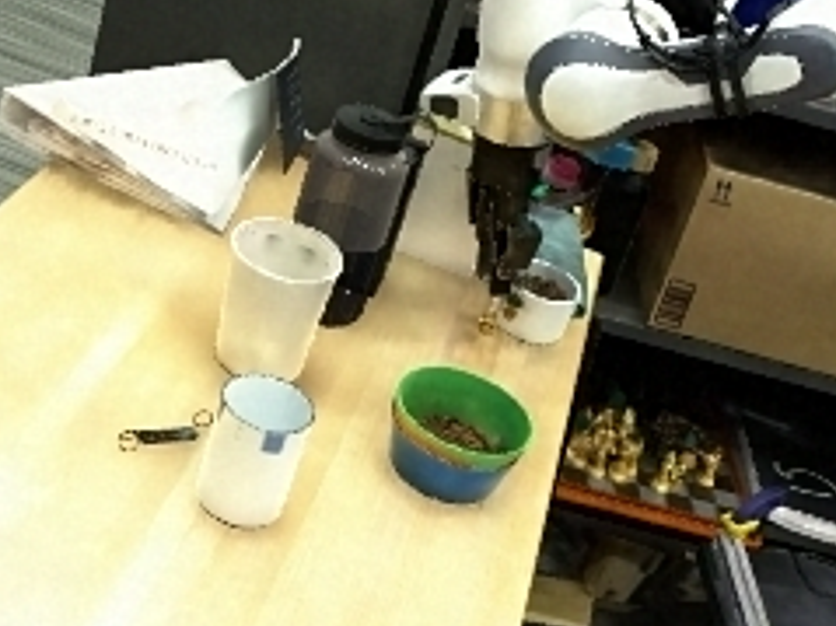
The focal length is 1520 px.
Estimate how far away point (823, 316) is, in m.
2.146
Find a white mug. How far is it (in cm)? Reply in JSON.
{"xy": [267, 407], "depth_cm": 120.6}
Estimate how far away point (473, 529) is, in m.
1.250
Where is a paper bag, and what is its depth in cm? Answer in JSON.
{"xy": [159, 145], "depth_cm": 154.6}
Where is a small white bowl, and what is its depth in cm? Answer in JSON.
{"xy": [515, 313], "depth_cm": 152.8}
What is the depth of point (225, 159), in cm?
160.1
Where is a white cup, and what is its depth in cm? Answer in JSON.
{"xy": [292, 260], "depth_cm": 138.9}
